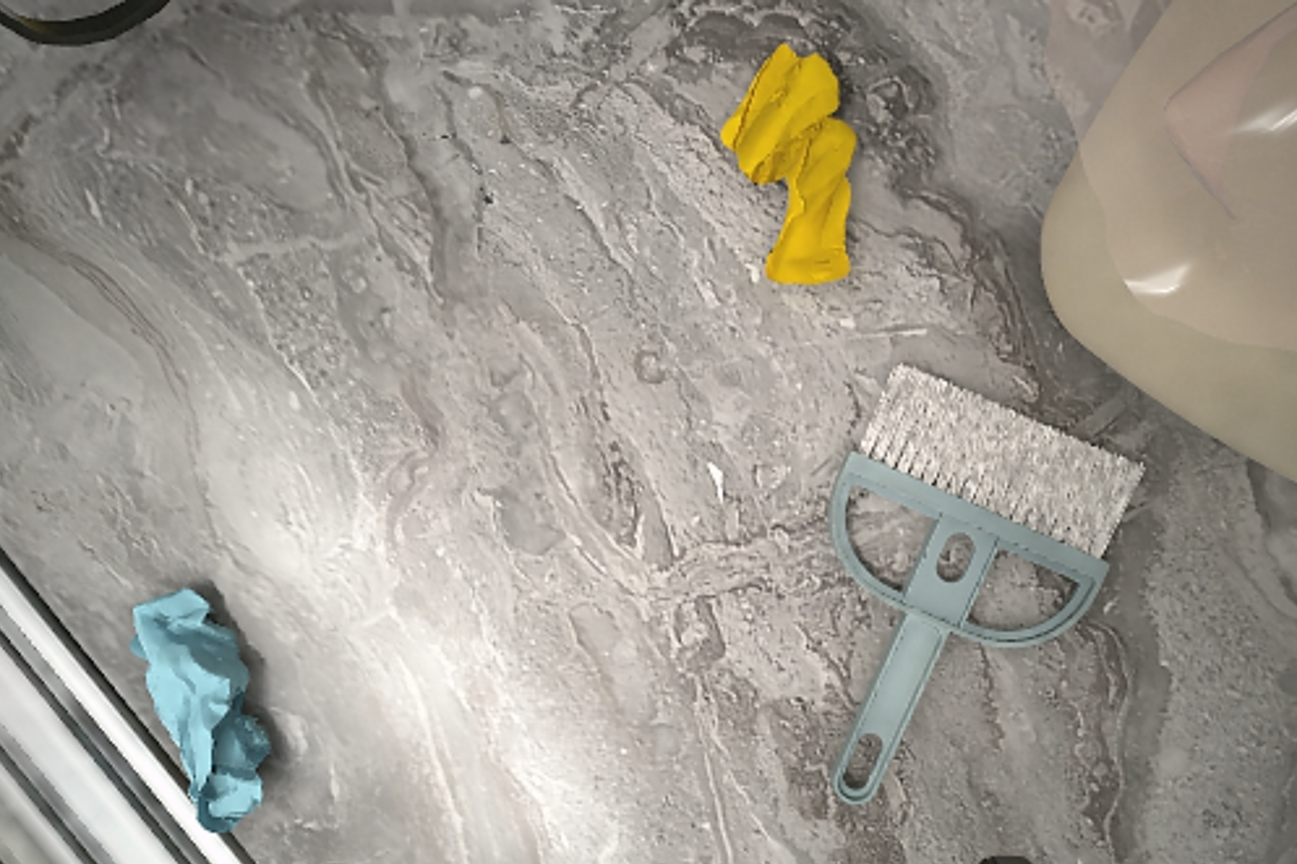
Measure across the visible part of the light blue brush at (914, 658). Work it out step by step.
Real size ~ 16.0 cm
Edge pixels: (854, 803), (1018, 412)
Size in pixels = sqrt((1018 - 854)**2 + (803 - 412)**2) = 424 px
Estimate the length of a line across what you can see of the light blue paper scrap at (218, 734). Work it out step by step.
Real size ~ 8.6 cm
Edge pixels: (164, 593), (248, 811)
Size in pixels = sqrt((248 - 164)**2 + (811 - 593)**2) = 234 px
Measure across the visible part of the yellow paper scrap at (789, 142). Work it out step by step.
Real size ~ 8.5 cm
Edge pixels: (764, 64), (834, 278)
Size in pixels = sqrt((834 - 764)**2 + (278 - 64)**2) = 225 px
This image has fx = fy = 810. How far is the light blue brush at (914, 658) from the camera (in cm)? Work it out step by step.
Depth = focal length * real size / size in pixels = 810 * 16.0 / 424 = 30.6 cm
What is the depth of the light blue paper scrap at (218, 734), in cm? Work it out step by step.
Depth = focal length * real size / size in pixels = 810 * 8.6 / 234 = 29.8 cm
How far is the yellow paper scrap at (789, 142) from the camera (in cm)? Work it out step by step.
Depth = focal length * real size / size in pixels = 810 * 8.5 / 225 = 30.6 cm
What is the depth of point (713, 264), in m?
0.311
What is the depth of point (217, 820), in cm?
30.2
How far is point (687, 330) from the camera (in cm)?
31.2
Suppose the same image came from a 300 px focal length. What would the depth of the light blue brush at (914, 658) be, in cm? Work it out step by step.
Depth = focal length * real size / size in pixels = 300 * 16.0 / 424 = 11.3 cm
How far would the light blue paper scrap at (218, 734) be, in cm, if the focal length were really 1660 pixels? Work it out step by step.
Depth = focal length * real size / size in pixels = 1660 * 8.6 / 234 = 61.0 cm
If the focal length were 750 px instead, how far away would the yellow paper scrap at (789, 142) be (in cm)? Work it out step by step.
Depth = focal length * real size / size in pixels = 750 * 8.5 / 225 = 28.3 cm
